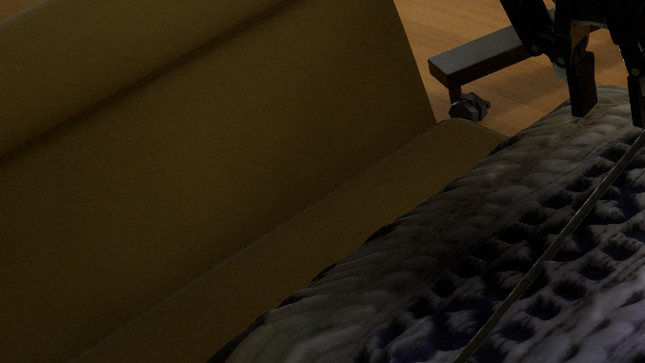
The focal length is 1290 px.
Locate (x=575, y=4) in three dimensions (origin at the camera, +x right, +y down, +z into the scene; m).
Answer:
(0.153, -0.107, 0.776)

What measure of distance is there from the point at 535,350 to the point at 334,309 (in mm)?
139

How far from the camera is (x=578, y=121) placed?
932 mm

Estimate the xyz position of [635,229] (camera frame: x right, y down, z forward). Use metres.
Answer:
(0.197, 0.030, 0.804)

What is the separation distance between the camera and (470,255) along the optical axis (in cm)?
81.6

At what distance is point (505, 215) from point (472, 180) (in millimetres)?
69

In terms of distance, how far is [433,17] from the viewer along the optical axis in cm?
246.3

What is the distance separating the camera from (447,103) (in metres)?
2.186

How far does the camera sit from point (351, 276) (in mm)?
841

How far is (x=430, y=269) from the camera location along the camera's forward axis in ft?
2.679

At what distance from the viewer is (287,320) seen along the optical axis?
0.821 m

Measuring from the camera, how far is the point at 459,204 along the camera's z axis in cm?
87.9

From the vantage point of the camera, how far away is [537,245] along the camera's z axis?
0.813 m

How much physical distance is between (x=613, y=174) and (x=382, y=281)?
0.169 m

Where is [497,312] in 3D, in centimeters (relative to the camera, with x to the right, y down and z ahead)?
(10.4, 7.7, 75.9)
